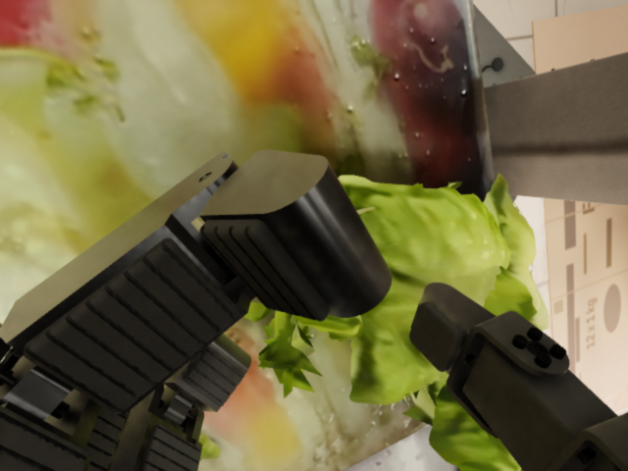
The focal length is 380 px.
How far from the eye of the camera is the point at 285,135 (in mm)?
204

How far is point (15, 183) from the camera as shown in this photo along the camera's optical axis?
0.552 feet

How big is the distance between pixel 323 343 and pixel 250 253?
0.629 ft

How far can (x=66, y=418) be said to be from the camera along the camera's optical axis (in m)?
0.075

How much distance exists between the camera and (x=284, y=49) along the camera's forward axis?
0.644 feet

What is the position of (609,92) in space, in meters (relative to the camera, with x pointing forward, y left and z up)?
(0.428, -0.334, 0.161)

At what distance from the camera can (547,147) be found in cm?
46.9

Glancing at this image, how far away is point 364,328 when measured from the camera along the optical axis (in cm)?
18.5

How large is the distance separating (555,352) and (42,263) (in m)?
0.208

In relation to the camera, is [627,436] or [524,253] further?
[524,253]

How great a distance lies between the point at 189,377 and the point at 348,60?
0.176 m

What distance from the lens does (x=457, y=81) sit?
23.4cm

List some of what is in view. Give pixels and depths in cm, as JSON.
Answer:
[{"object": "green lettuce leaf", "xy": [287, 359], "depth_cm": 18.1}]

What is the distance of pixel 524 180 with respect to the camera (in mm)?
568

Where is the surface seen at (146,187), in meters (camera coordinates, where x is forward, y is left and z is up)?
(0.186, 0.082, 0.023)

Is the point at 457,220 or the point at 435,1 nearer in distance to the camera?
the point at 457,220

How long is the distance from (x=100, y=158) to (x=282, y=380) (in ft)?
0.441

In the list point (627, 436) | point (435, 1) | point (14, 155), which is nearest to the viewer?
point (627, 436)
